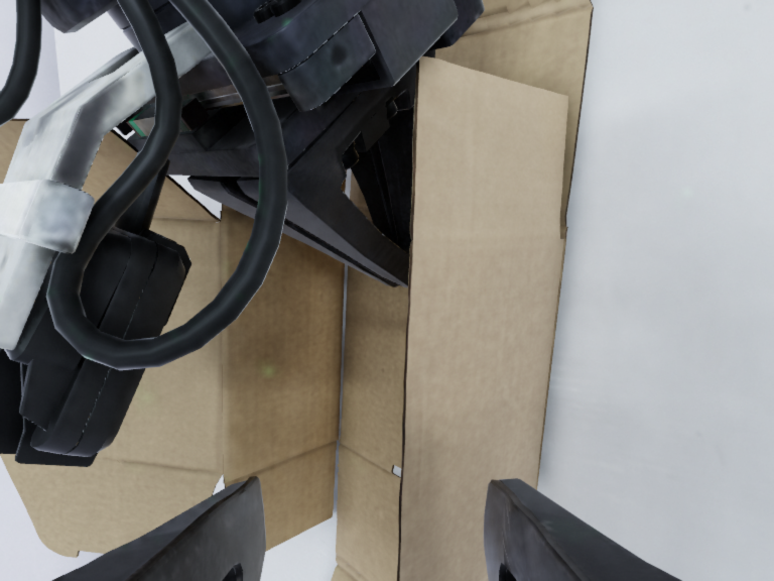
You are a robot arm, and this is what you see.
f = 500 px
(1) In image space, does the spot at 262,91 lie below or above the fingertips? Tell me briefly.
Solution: In the shot, the spot at 262,91 is above the fingertips.
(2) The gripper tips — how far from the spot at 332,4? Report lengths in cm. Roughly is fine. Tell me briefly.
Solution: The gap is 9 cm.
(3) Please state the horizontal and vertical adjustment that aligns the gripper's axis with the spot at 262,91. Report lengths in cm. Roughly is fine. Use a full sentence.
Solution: The gripper should go 2 cm to the left and 7 cm up.
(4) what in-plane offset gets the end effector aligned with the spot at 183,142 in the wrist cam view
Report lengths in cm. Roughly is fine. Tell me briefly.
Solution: Roughly 5 cm to the left and 6 cm up.
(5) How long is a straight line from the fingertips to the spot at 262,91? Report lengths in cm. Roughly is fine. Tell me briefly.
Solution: About 7 cm straight-line.
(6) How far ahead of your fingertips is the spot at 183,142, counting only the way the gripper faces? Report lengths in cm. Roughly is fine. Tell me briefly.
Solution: Close to 6 cm.
